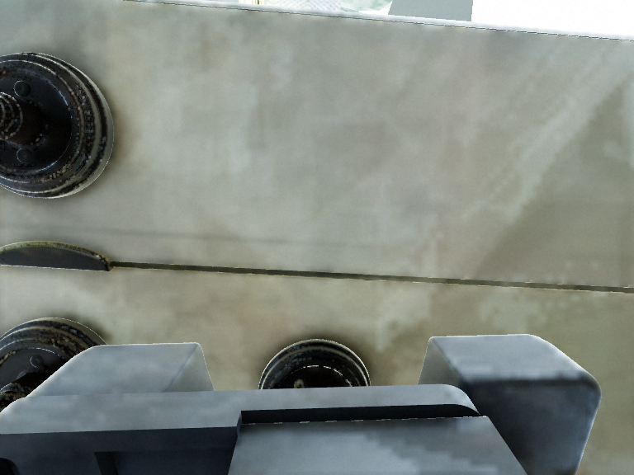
Prompt: please estimate depth for the point at 134,232
A) 3.5 inches B) 5.8 inches
Response: B) 5.8 inches

Prompt: At what distance from the camera does the point at 128,35 appear?
A) 21.3 inches B) 10.8 inches C) 2.8 inches D) 5.4 inches
Response: D) 5.4 inches

Prompt: From where this photo was taken, how far away is the point at 171,159?
A) 8.2 inches B) 5.7 inches
Response: B) 5.7 inches

Prompt: How far back from the lens is the point at 376,216?
A) 9.9 inches B) 27.7 inches C) 5.9 inches D) 16.6 inches
Response: C) 5.9 inches

Prompt: distance camera the point at 267,7
A) 1.4 inches B) 3.5 inches C) 5.6 inches D) 2.2 inches
Response: C) 5.6 inches

